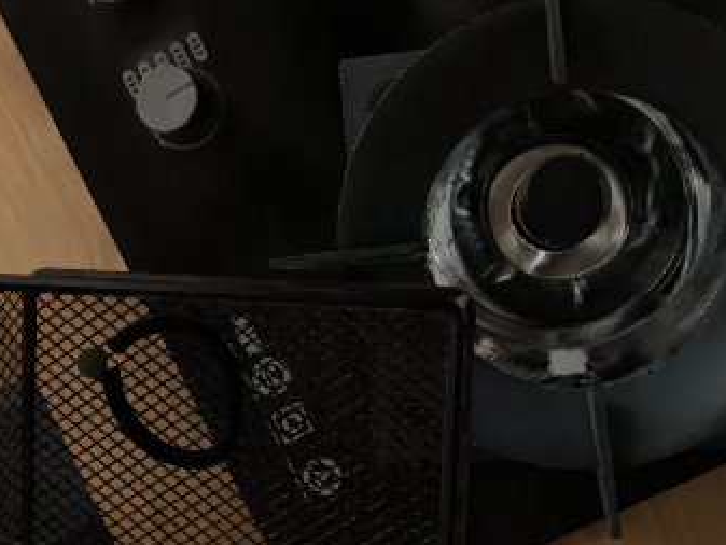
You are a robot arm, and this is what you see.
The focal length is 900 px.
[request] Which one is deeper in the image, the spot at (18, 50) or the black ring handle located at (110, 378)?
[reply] the spot at (18, 50)
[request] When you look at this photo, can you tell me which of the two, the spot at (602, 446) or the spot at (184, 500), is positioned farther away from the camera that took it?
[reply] The spot at (602, 446) sits farther back.
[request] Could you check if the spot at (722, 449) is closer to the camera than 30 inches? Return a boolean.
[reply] true
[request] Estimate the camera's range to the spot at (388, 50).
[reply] About 20.4 inches from the camera.
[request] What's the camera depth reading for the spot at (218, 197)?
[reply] Maybe 21.0 inches.
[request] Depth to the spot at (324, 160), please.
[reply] I'd estimate 20.6 inches.
